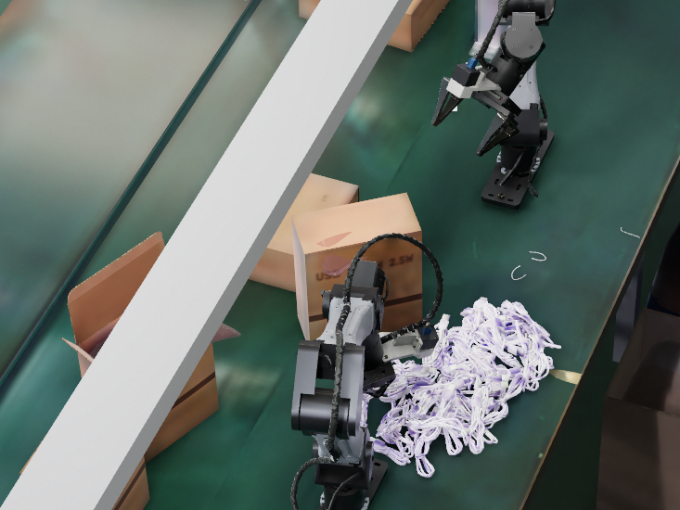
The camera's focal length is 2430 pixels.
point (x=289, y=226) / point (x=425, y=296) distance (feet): 0.8
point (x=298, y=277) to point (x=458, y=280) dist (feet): 1.0
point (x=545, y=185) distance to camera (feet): 13.7
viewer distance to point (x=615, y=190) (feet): 13.7
